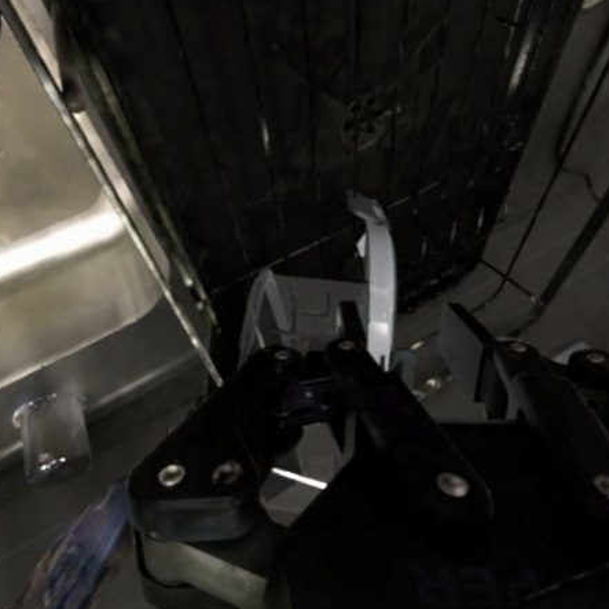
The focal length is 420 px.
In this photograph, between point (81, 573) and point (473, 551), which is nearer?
point (473, 551)

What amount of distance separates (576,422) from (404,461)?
1.48 inches

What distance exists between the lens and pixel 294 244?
0.305 metres

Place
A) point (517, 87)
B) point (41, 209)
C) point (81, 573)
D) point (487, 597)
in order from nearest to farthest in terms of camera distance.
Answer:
point (487, 597) < point (81, 573) < point (517, 87) < point (41, 209)

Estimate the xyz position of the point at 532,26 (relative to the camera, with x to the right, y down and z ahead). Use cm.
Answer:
(15.0, -18.5, 26.1)

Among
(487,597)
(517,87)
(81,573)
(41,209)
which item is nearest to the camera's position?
(487,597)

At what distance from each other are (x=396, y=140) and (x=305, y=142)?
7.7cm

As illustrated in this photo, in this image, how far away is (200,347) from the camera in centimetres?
16.3

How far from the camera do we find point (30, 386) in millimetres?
313

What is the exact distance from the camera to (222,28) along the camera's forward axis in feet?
0.562

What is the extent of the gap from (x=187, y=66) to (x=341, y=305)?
11.0 cm

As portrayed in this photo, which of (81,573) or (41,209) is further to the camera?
(41,209)

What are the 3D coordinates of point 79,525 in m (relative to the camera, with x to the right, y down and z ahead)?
(-0.092, 0.088, 0.175)

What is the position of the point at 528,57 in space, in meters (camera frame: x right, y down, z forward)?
(0.155, -0.173, 0.276)

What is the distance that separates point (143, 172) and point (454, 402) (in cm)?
37.7

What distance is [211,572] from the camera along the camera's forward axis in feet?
0.240

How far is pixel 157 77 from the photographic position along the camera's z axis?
171mm

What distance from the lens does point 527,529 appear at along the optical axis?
6.9cm

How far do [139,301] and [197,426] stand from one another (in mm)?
265

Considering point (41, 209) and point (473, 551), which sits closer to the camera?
point (473, 551)

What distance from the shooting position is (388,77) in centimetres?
24.1

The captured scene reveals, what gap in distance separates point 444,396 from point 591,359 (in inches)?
12.95

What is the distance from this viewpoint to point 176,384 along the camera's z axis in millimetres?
413
